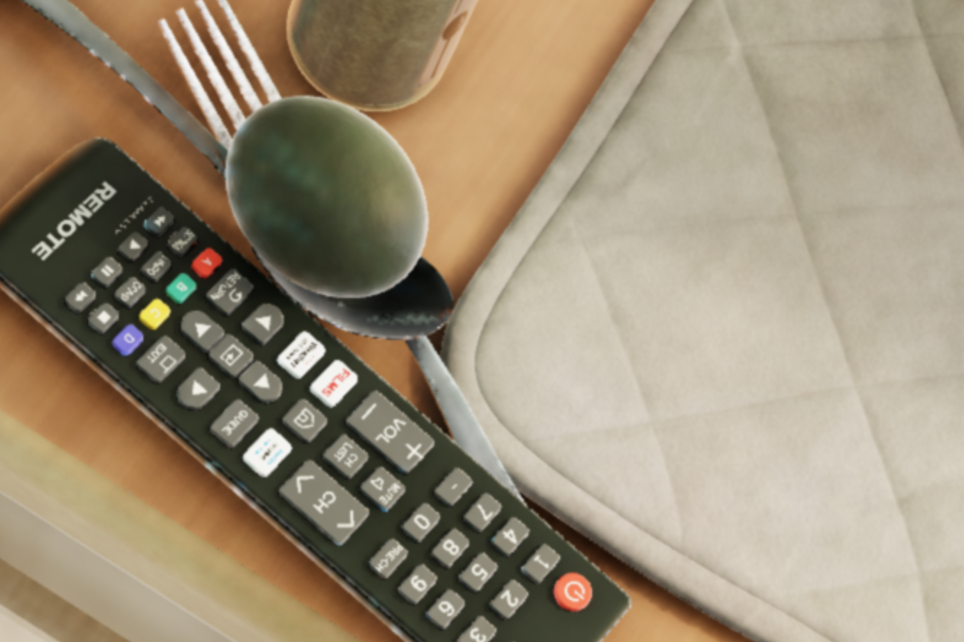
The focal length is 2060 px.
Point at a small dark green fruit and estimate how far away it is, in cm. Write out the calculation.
Location: (303, 171)
Edge pixels: (247, 117), (406, 276)
Apparent span = sqrt((406 - 247)^2 + (276 - 117)^2) = 225 px
Physical span ≈ 5.1 cm
Distance from the camera = focal length * physical span / apparent span = 2060 * 5.1 / 225 = 46.7 cm
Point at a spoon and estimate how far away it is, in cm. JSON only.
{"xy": [80, 29], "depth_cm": 50.3}
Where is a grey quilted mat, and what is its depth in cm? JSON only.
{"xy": [940, 360], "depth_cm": 53.6}
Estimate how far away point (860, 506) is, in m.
0.52
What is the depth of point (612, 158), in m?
0.53
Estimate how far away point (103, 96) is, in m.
0.51
